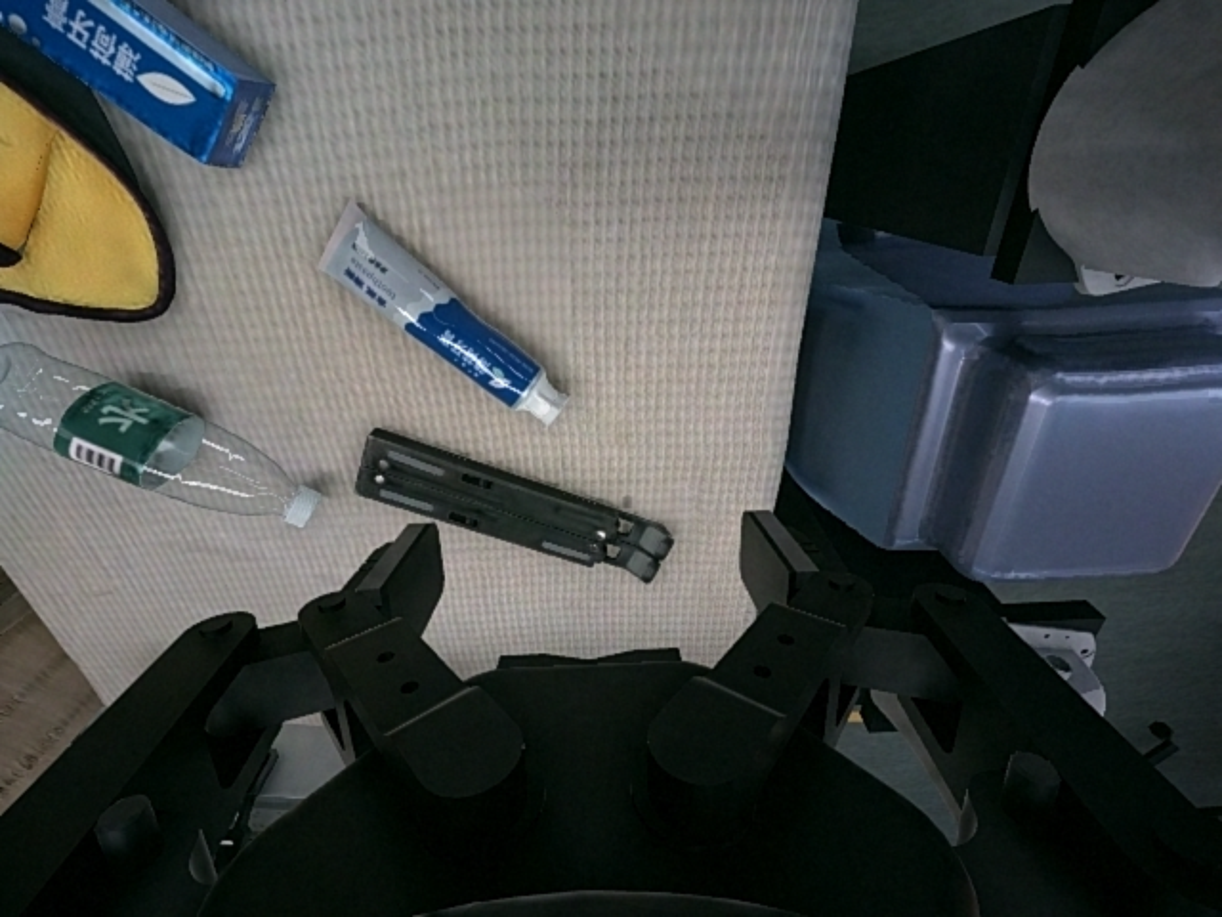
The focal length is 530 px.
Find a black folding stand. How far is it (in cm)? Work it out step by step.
Location: (392, 484)
Edges: (361, 459), (662, 559)
Span in pixels = sqrt((662 - 361)^2 + (559 - 459)^2) = 317 px
True span ≈ 27.3 cm
Depth = focal length * true span / span in pixels = 530 * 27.3 / 317 = 45.6 cm
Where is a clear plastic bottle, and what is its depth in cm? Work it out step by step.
Location: (54, 423)
Edges: (124, 481), (159, 399)
Span in pixels = sqrt((159 - 124)^2 + (481 - 399)^2) = 89 px
True span ≈ 6.3 cm
Depth = focal length * true span / span in pixels = 530 * 6.3 / 89 = 37.5 cm
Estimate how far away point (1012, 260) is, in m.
0.365
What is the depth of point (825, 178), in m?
0.349
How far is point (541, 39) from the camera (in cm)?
31.2
